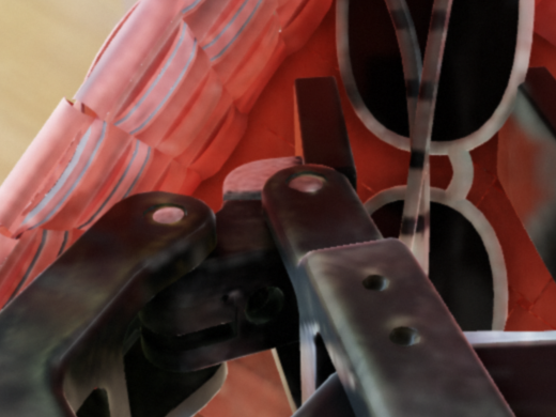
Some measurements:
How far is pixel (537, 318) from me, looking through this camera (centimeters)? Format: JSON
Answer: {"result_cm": 18.7}
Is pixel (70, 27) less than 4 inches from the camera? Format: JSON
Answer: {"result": false}
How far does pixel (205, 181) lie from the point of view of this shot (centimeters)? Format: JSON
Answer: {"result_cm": 19.3}
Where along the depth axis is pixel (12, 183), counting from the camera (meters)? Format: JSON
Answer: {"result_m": 0.109}
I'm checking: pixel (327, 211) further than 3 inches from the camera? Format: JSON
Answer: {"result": true}
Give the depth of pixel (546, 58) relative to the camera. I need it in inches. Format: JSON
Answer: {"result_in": 7.4}
